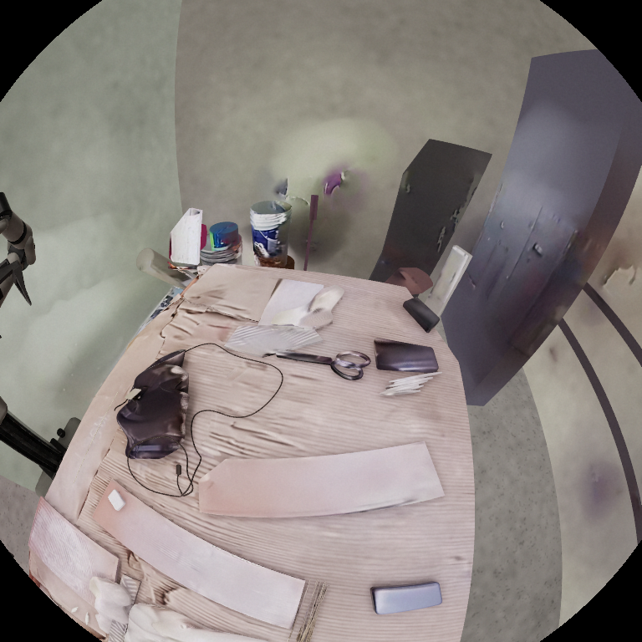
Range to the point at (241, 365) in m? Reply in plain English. The point at (241, 365) appears at a camera distance of 0.650m.
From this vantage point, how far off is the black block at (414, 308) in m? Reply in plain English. The estimated depth of the black block at (414, 308) from the camera is 0.842m.
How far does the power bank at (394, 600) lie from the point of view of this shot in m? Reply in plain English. In this image, the depth of the power bank at (394, 600) is roughly 0.265m.
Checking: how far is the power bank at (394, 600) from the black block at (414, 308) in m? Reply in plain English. Straight-line distance, the power bank at (394, 600) to the black block at (414, 308): 0.797m.
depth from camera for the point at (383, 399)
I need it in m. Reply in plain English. The distance from the camera to the point at (383, 399) is 0.606m.
